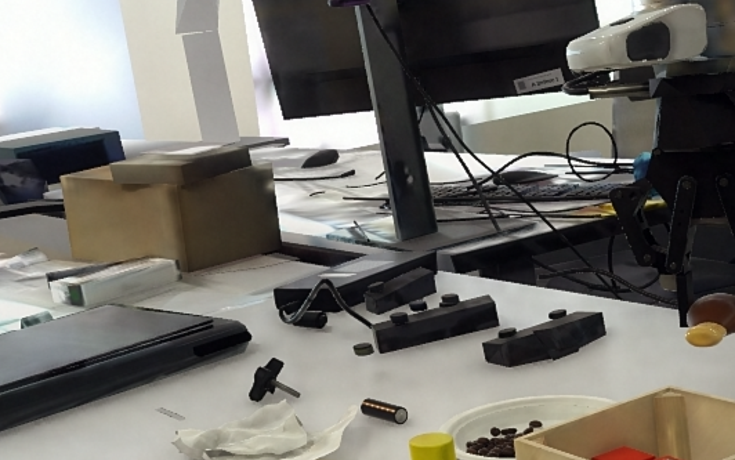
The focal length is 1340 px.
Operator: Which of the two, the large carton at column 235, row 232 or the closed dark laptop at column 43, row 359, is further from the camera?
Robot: large carton
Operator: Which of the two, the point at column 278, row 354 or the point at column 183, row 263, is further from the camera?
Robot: point at column 183, row 263
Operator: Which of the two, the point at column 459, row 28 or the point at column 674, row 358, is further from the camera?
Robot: point at column 459, row 28
